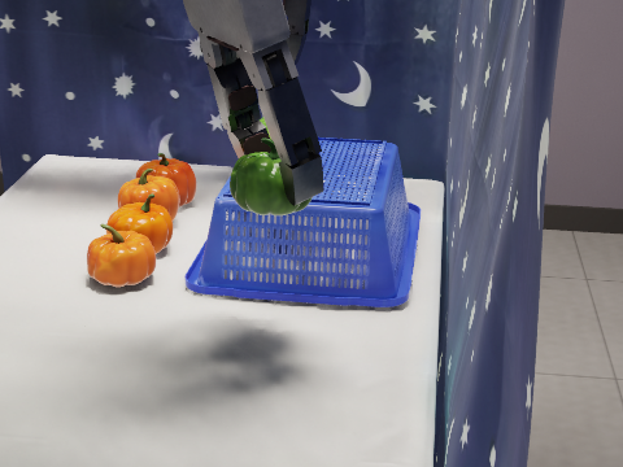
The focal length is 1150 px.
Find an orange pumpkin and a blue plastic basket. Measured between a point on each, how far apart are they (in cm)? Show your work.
Orange pumpkin: at (109, 257), depth ≈ 132.0 cm
Blue plastic basket: at (383, 219), depth ≈ 130.7 cm
Offset in the image plane ≈ 31.6 cm
Depth offset = 132.0 − 130.7 = 1.3 cm
Distance = √(offset in the image plane² + depth offset²) = √(31.6² + 1.3²) = 31.6 cm
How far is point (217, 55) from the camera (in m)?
1.143
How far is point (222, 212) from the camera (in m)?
1.322
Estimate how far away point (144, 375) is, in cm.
115.1
